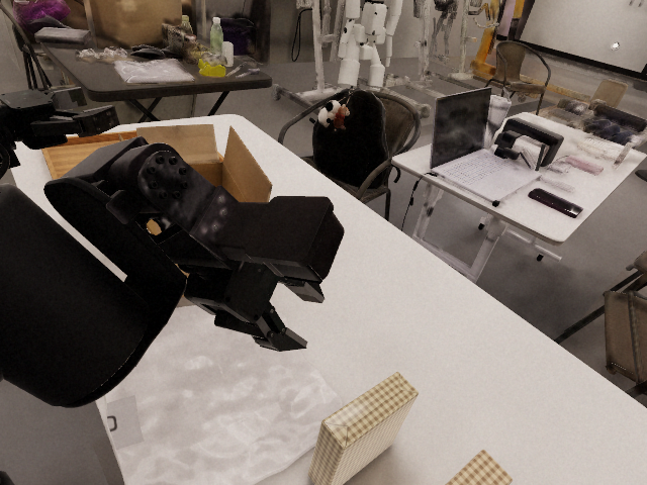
Comparing the dark rounded bar at pixel x=549, y=202 and the surface at x=479, y=413, the smaller distance from the camera belongs to the surface at x=479, y=413.
distance from the surface at x=23, y=238 to the dark rounded bar at pixel x=549, y=202 is roughly 1.35 m
distance from the surface at x=617, y=395 to the laptop at pixel x=501, y=178 is roughly 0.91 m
For the bottle at pixel x=218, y=34 versus the laptop at pixel x=501, y=178, the deeper object is the bottle.
The distance between the camera and the backpack at pixel x=339, y=131 comes out to 1.62 m.
